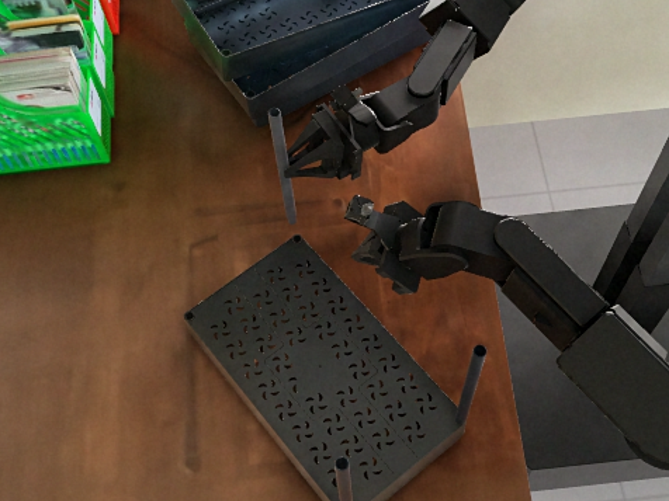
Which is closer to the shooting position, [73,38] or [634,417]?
[634,417]

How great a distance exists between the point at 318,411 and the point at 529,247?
0.423 m

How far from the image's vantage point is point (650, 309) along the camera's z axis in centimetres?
175.0

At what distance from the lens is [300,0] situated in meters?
1.589

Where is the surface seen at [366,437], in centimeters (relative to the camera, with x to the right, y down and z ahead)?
(4.4, 26.1, 124.7)

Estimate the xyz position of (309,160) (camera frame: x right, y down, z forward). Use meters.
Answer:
(-0.034, -0.124, 1.232)

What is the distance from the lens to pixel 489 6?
53.09 inches

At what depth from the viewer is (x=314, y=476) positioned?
4.016 feet

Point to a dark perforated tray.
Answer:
[315, 366]

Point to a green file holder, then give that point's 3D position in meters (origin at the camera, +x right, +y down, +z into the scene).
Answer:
(100, 128), at (-0.392, -0.205, 1.500)

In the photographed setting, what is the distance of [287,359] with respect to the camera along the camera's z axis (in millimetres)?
1306

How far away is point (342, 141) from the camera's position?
126.1cm

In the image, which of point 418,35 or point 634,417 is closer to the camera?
point 634,417

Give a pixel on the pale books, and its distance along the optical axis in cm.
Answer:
(28, 93), 138.2 cm

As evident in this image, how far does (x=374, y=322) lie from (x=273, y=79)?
19.13 inches

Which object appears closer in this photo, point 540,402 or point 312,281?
point 312,281

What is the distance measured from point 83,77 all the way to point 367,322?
0.622 m

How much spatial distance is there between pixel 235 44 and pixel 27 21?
13.46 inches

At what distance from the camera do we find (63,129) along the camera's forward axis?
1453 mm

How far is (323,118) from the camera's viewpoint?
125.3 centimetres
